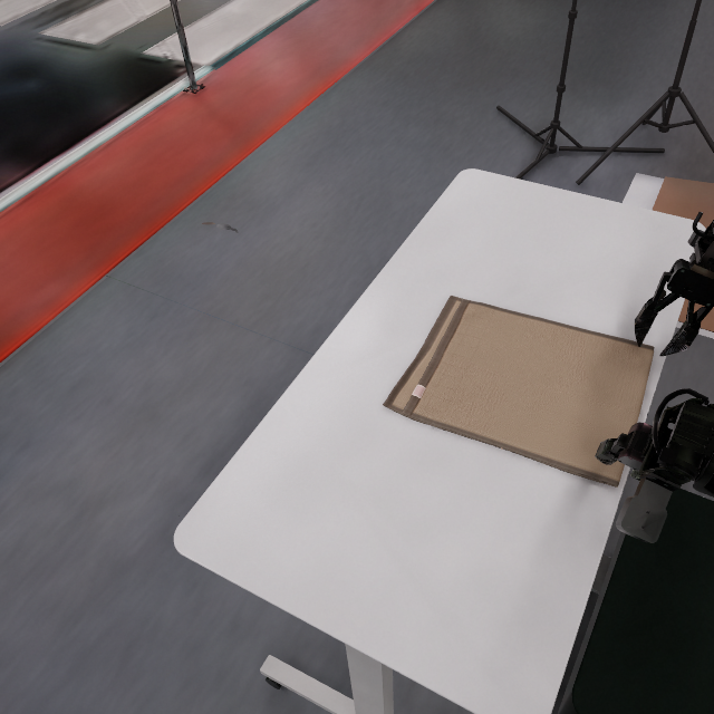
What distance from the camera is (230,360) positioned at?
242.5 centimetres

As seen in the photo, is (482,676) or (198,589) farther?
(198,589)

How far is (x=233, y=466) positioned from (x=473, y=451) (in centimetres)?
40.2

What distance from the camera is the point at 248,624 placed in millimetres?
1760

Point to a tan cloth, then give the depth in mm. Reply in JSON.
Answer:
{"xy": [472, 379], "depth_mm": 1237}

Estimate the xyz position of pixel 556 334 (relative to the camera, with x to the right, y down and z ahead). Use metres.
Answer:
(0.384, -0.044, 1.308)

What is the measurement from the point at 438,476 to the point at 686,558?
729mm

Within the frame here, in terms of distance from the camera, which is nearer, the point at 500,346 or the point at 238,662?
the point at 500,346

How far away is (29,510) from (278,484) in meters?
1.29

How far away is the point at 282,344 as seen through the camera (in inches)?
97.13

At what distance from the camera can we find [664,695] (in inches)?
50.53

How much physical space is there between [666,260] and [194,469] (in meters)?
1.45

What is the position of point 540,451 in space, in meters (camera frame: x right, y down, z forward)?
(0.304, 0.156, 1.123)

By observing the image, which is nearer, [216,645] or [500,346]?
[500,346]

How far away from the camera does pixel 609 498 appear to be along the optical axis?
106.2cm

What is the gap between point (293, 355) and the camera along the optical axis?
95.44 inches

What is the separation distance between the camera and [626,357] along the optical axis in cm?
126.0

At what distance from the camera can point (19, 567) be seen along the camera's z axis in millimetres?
1913
